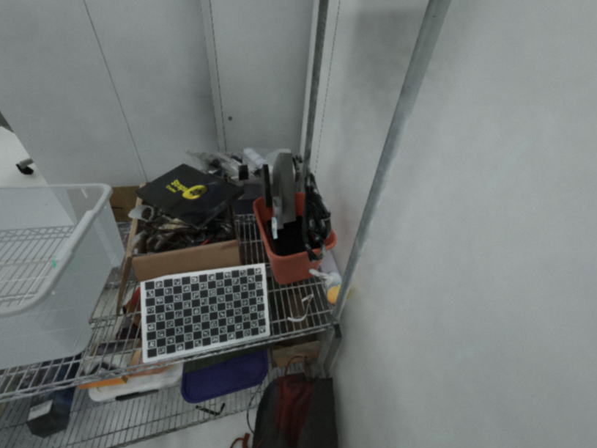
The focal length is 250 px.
Prompt: Can you tell me whether the calibration board at 240,300 or the rucksack at 293,413 is closer to the camera?
Response: The calibration board.

Prompt: If I drew a straight line from the point at 310,324 to the rucksack at 293,413, how long would it be? Say it as you would aloud.
Response: Four hundred nineteen millimetres.

Prompt: How far away from the viewer does the point at 179,136 sit? Say it as you would aloud.
Response: One thousand four hundred sixteen millimetres.

